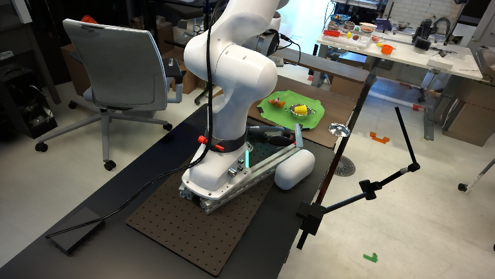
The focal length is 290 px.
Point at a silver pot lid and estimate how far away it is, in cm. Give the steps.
Position in the image: (337, 132)
Edges: (328, 130), (349, 130)
Size in the image = 349 - 328 = 21 px
Actual size ≈ 9.8 cm
Distance from the camera = focal length · actual size / size in the image = 290 · 9.8 / 21 = 135.3 cm
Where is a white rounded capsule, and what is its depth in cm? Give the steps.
Position in the image: (287, 172)
Edges: (275, 183), (313, 154)
Size in the image = √((313 - 275)² + (183 - 154)²) = 48 px
Actual size ≈ 15.8 cm
Distance from the camera = focal length · actual size / size in the image = 290 · 15.8 / 48 = 95.5 cm
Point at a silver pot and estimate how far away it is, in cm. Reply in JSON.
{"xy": [292, 108], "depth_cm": 134.9}
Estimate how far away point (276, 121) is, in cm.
129.2
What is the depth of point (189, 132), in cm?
113.1
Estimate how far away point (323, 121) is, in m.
1.317
